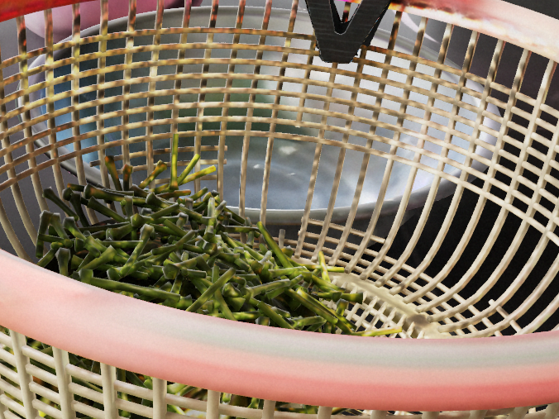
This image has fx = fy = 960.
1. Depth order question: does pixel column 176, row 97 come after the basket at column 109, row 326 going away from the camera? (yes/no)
yes
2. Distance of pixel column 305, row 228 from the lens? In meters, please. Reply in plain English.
Pixel column 305, row 228 sits about 0.372 m away.
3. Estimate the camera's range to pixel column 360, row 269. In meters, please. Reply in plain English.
Around 0.360 m.
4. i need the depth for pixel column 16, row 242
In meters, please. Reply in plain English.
Depth: 0.320 m.
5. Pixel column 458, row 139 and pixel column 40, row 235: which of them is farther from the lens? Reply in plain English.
Pixel column 458, row 139 is more distant.
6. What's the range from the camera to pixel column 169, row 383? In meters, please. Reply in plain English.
Close to 0.269 m.
